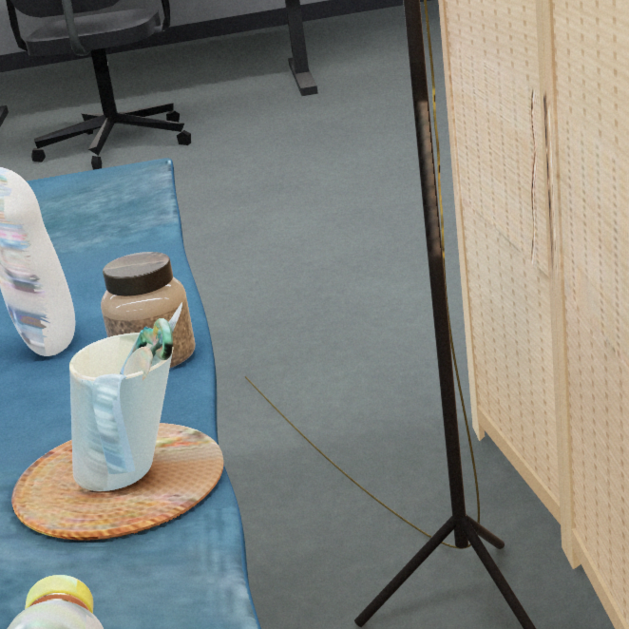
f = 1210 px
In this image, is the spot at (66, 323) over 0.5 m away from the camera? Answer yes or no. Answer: yes
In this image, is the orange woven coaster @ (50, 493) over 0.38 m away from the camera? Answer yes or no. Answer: yes
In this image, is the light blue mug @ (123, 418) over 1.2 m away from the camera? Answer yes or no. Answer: no
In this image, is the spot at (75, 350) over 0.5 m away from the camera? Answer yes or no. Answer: yes
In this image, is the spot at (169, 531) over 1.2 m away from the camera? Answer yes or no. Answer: no
